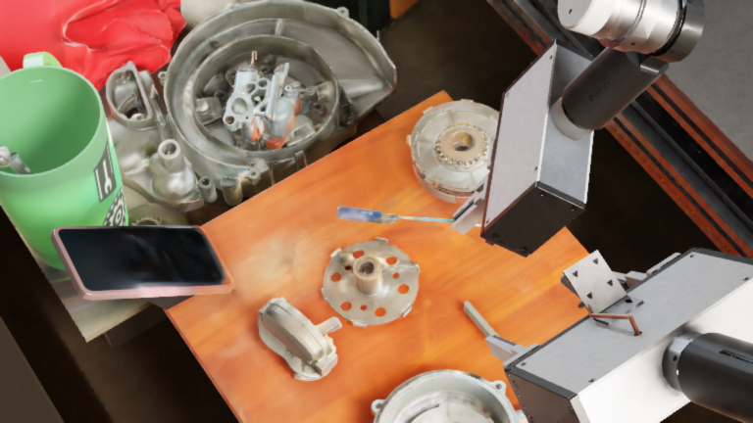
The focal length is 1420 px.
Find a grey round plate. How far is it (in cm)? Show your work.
Pixel: (369, 288)
Opposite edges: (323, 296), (419, 269)
Size in pixels = sqrt((419 - 323)**2 + (296 - 269)**2) = 100 px
True size ~ 9.1 cm
Depth = focal length * true size / size in pixels = 1420 * 9.1 / 100 = 129.2 cm
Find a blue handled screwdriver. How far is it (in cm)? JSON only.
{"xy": [349, 215], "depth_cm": 123.4}
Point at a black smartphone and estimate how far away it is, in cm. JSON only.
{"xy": [117, 256], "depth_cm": 123.5}
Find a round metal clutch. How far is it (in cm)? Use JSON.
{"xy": [474, 176], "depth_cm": 131.3}
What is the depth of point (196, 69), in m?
1.489
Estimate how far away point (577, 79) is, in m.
1.061
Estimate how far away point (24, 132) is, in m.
1.359
